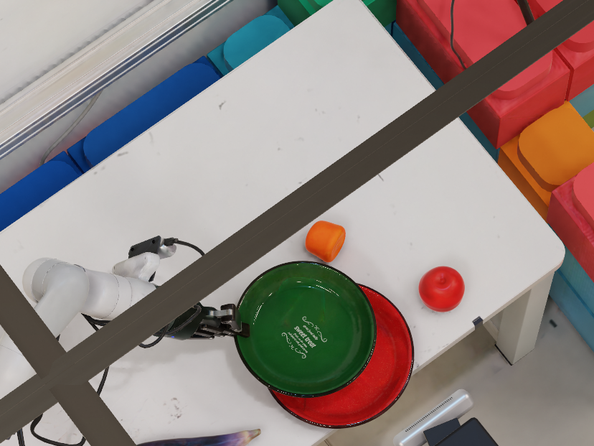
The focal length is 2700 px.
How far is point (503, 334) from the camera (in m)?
4.83
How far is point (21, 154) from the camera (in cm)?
480.9
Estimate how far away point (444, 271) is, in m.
4.34
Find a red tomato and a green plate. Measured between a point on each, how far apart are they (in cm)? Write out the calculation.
Red tomato: pixel (447, 281), depth: about 433.5 cm
Green plate: pixel (304, 345), depth: about 428.0 cm
Gap across the image: about 25.1 cm
Depth gap = 433.5 - 428.0 = 5.5 cm
Total distance = sqrt(gap across the image^2 + depth gap^2) = sqrt(25.1^2 + 5.5^2) = 25.7 cm
